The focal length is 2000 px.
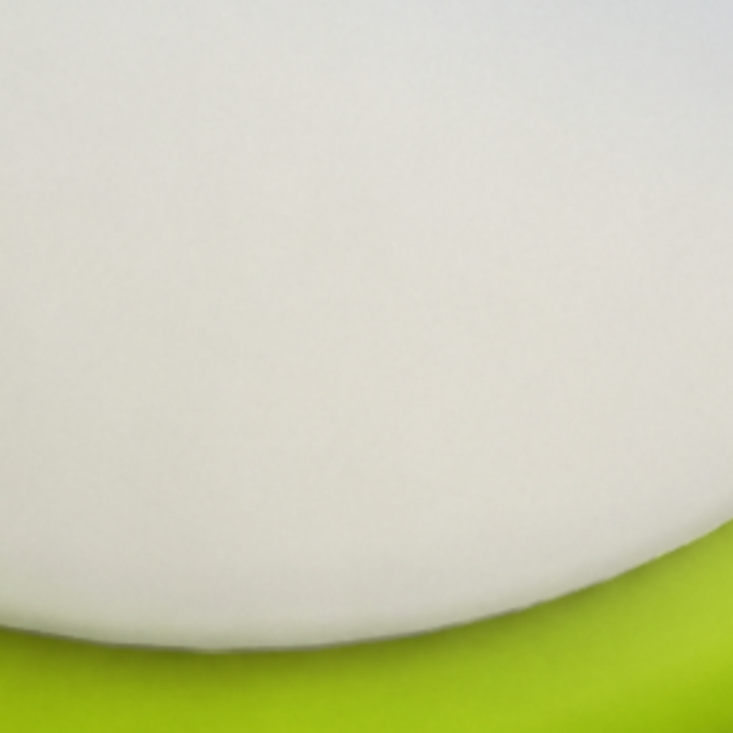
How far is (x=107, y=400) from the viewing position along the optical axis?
10.9cm

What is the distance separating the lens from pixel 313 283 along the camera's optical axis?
112mm

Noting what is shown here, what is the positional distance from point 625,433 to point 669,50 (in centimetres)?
2.3

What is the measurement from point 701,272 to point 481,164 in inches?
0.54

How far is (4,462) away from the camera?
0.11 meters

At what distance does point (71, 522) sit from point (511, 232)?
1.16 inches

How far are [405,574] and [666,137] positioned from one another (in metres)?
0.03

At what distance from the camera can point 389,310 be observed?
0.366 feet

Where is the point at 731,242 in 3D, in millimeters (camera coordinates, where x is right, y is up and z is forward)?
(21, 7, 114)

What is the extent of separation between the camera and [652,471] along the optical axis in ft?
0.36

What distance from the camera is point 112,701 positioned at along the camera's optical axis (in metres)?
0.12

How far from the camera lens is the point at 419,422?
0.11 m

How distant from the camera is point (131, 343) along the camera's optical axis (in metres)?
0.11

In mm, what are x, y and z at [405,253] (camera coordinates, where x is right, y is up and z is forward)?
(2, 6, 112)

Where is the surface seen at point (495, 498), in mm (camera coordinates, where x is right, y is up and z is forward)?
(7, -7, 109)

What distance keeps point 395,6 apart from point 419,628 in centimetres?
3.6

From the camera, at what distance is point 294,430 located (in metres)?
0.11
